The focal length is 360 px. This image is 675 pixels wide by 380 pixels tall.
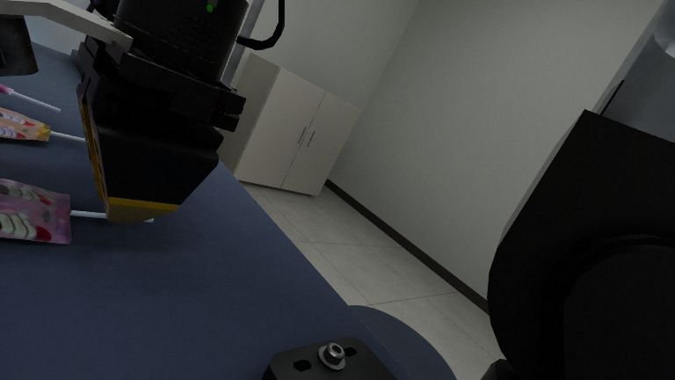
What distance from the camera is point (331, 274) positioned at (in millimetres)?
2041

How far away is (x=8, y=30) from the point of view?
146mm

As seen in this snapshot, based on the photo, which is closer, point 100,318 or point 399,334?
point 100,318

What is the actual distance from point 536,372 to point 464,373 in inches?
76.51

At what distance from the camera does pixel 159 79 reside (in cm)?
15.4

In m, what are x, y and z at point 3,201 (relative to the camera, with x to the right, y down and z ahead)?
(-0.171, 0.006, 0.182)

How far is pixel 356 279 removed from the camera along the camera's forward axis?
2.13 meters

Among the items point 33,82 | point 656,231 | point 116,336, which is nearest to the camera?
point 656,231

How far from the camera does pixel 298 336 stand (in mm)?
211

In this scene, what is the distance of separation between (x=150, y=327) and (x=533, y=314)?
16.1cm

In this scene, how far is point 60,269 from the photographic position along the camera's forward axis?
0.17 meters

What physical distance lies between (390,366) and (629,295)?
18.5 centimetres

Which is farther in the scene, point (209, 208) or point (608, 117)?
point (209, 208)

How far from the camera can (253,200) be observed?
0.38m

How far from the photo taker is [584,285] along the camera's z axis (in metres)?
0.07

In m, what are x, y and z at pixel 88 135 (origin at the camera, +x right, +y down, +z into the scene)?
(-0.142, -0.031, 0.203)

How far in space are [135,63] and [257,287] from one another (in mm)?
151
